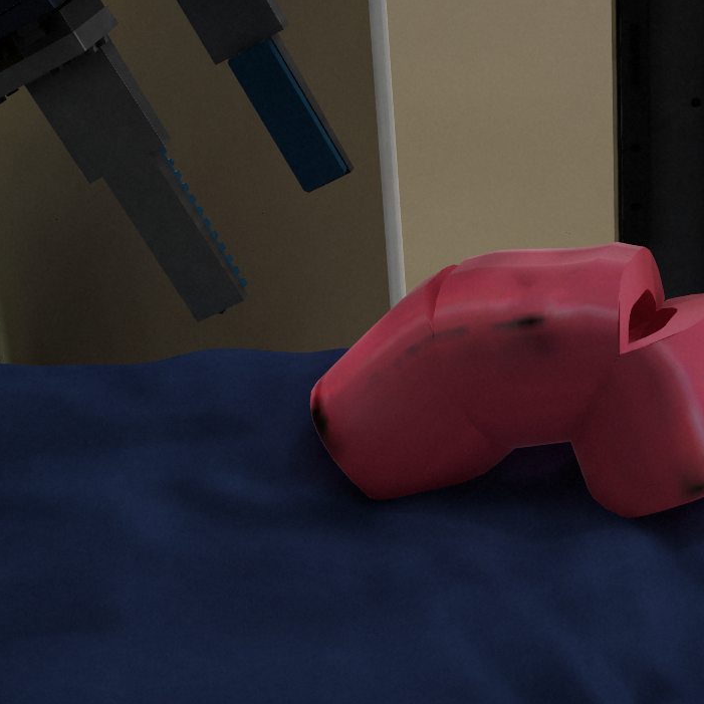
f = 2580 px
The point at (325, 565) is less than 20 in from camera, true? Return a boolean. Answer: False
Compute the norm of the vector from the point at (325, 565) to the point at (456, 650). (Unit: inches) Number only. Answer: 2.3
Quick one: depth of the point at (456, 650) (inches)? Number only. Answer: 28.9
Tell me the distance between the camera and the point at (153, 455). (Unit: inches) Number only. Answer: 32.6
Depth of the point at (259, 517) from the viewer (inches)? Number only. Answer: 31.2
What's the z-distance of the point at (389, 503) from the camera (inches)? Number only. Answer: 31.4
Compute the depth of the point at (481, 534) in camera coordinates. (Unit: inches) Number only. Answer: 30.9
